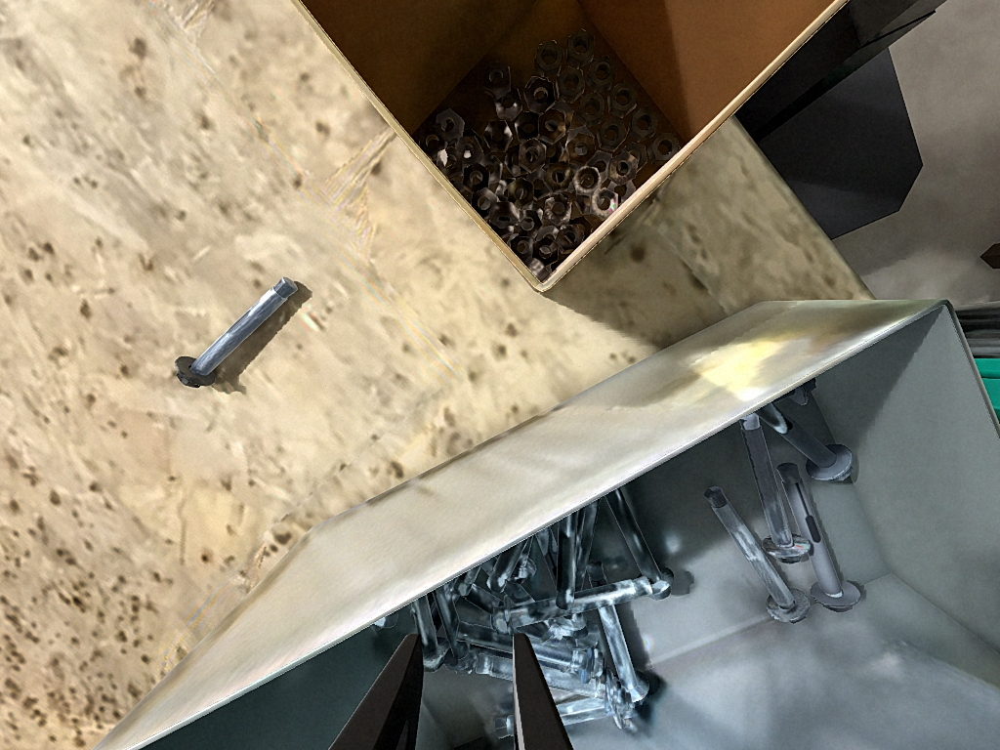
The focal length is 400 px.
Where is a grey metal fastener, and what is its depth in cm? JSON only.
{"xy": [776, 583], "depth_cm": 22.3}
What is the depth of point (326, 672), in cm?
22.0
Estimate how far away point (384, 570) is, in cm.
14.2
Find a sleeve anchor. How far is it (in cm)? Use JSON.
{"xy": [531, 614], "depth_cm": 21.3}
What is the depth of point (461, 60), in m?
0.19
